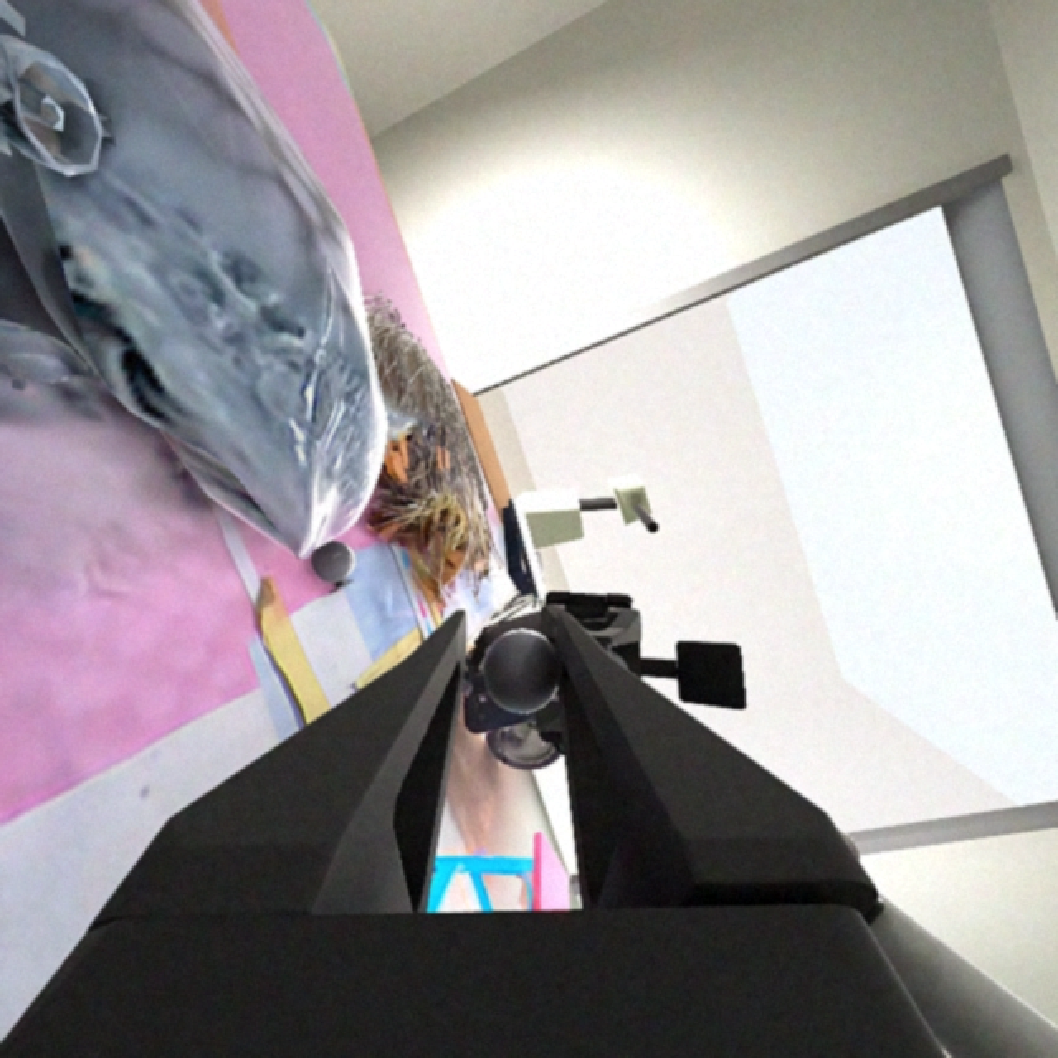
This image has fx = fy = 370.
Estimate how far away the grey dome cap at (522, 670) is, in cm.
10.8
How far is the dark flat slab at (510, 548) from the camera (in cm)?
62.3
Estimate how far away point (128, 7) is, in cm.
11.3
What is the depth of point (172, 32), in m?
0.12
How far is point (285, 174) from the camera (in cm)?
14.5
